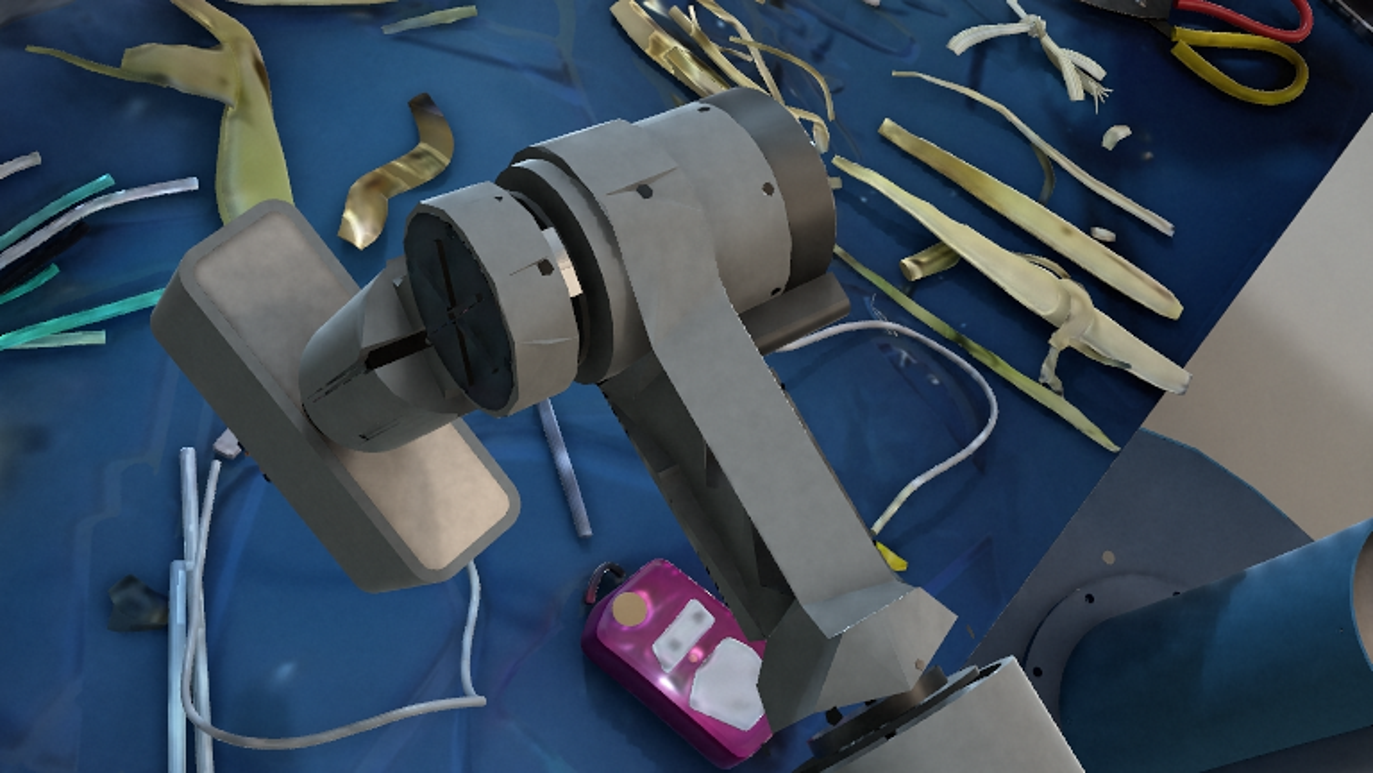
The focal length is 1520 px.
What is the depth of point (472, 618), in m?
0.73
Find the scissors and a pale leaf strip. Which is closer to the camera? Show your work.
Scissors: pixel (1157, 9), depth ≈ 99.6 cm
Pale leaf strip: pixel (1061, 235), depth ≈ 90.3 cm
Comparison: 90.3 < 99.6
Answer: pale leaf strip
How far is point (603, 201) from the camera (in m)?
0.37
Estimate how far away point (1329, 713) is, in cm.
98.6
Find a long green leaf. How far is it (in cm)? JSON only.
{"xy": [244, 133], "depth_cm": 77.7}
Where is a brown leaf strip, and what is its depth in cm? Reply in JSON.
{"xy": [424, 163], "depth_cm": 81.7}
